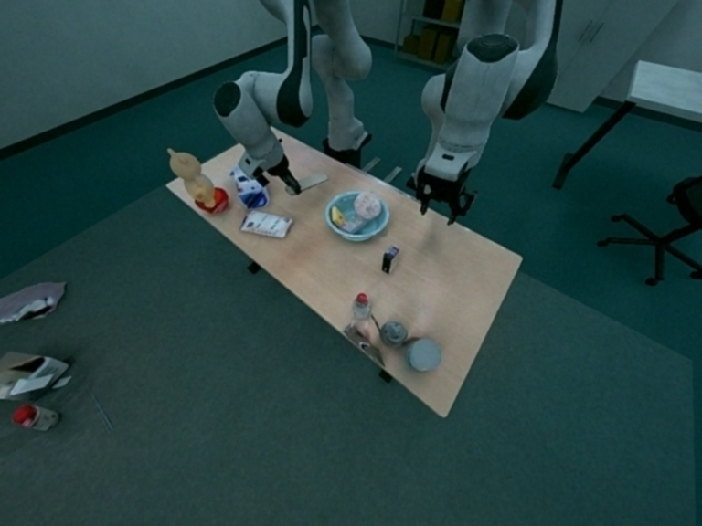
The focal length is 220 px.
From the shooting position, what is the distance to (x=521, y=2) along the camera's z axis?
40.1 centimetres

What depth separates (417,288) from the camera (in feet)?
2.423

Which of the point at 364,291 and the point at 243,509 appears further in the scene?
the point at 243,509

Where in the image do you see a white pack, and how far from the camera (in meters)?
[276, 224], 0.848 meters

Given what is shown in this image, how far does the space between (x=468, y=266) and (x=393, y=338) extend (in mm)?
429

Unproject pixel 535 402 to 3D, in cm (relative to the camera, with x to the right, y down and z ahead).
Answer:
(102.1, 77.3, 120.0)

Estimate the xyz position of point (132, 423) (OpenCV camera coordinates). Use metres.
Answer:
(-1.169, 0.857, 1.157)

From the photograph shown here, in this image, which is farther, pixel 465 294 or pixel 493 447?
pixel 493 447

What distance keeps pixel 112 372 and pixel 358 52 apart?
6.745 feet

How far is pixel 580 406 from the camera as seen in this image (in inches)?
46.84

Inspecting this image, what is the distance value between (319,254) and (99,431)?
1554mm

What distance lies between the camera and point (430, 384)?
1.957 ft

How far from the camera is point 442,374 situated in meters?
0.609

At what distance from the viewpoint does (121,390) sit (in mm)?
1232

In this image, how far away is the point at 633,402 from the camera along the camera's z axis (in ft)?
3.936

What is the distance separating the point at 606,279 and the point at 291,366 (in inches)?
89.67

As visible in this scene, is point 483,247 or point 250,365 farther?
point 250,365

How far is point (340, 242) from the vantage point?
32.77 inches
